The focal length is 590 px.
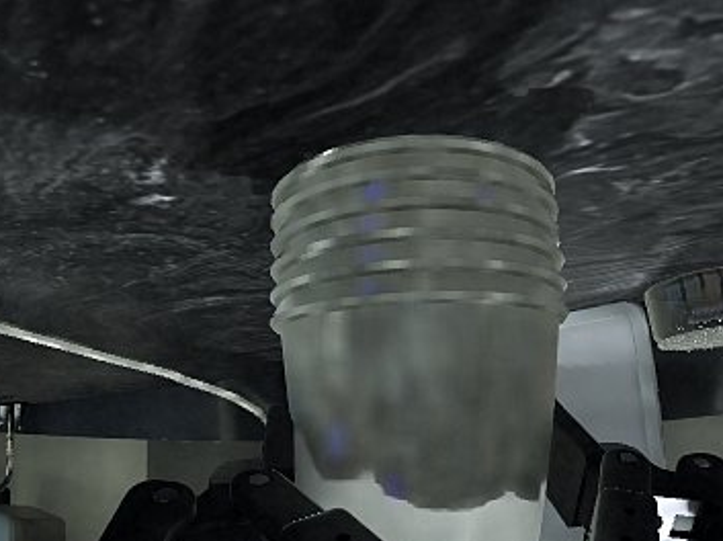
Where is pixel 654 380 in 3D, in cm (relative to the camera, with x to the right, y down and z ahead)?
(23.9, 8.4, 43.2)

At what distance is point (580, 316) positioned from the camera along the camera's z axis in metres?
0.475

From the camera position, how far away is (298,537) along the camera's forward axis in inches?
3.42

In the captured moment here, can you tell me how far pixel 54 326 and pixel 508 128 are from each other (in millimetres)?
471

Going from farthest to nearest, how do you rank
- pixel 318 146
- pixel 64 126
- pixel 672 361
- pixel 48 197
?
pixel 672 361 > pixel 48 197 > pixel 318 146 > pixel 64 126

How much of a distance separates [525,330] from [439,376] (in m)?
0.024

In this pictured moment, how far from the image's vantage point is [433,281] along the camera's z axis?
0.404 ft

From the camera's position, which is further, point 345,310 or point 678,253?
point 678,253

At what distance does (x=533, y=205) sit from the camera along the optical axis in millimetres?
138

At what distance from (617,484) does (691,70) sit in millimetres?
132

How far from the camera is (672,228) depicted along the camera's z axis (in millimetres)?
300

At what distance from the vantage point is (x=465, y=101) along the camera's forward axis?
7.38 inches

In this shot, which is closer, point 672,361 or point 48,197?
point 48,197

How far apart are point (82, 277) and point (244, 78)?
248 mm

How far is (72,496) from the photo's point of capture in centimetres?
133.7

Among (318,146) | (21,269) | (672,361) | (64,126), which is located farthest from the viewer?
(672,361)

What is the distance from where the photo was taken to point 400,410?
0.398 ft

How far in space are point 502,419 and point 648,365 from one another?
374mm

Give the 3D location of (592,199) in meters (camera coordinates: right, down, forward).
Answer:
(0.110, -0.034, 0.265)

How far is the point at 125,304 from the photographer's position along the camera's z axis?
0.431 meters

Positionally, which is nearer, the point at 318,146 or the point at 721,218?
the point at 318,146

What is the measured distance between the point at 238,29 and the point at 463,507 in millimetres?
132

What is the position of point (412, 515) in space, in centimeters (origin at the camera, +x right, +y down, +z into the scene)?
(1.2, 5.2, 11.7)
